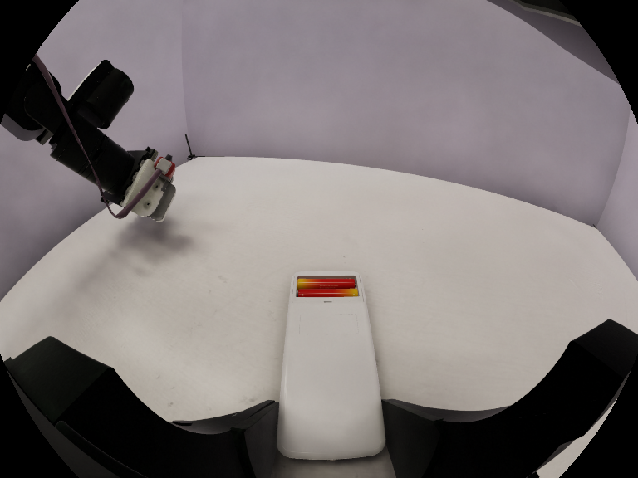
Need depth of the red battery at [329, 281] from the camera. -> 17.1 centimeters
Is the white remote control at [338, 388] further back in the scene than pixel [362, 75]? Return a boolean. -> false
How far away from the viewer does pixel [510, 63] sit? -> 24.4 centimeters
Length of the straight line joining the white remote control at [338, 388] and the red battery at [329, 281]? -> 8.1 centimeters
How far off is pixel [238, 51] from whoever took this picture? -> 40.1 centimeters
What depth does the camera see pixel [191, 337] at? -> 14.5 centimeters
